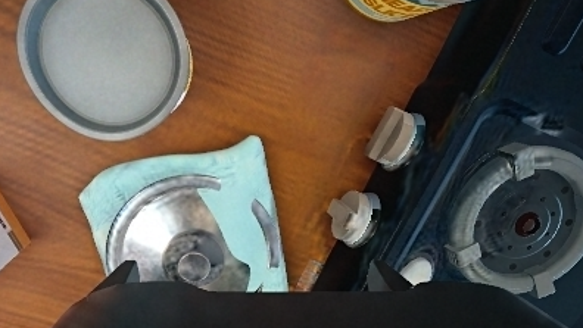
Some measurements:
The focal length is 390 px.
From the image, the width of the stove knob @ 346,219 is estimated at 2.0 cm.
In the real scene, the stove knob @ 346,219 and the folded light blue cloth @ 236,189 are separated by 6.2 cm, point to point.
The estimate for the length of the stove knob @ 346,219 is 2.9 cm.
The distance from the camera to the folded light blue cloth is 21.3 cm.
